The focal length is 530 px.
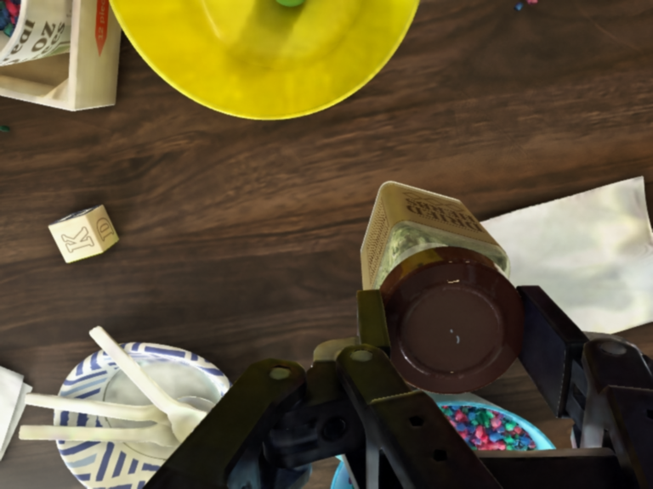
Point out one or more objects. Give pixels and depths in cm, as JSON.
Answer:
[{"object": "plastic utensil", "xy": [60, 433], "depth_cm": 40.5}, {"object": "spoon", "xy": [132, 412], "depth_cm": 41.1}, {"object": "pale utensil", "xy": [184, 413], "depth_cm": 42.4}, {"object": "cream wooden cube", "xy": [99, 235], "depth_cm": 37.3}]

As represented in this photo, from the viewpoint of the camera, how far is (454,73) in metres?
0.360

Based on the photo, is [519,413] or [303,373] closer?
[303,373]

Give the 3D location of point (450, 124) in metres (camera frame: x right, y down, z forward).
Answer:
(0.087, -0.084, 0.370)

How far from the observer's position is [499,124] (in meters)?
0.370

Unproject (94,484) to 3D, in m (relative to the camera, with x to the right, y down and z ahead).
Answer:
(-0.186, 0.193, 0.424)

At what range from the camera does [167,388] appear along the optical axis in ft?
1.438

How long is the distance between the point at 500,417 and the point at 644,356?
293 millimetres

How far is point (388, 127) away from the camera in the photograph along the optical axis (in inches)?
14.63

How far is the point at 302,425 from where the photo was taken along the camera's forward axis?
0.380 feet

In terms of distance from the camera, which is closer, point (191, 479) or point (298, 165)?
point (191, 479)

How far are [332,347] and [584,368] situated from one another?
0.191 feet

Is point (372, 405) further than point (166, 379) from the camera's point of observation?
No

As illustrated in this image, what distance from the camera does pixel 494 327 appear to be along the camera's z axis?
155 mm

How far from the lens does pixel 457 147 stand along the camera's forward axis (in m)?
0.375

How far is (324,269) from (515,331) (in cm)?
25.7

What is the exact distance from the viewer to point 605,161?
37.7 centimetres

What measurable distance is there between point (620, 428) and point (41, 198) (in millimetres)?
404
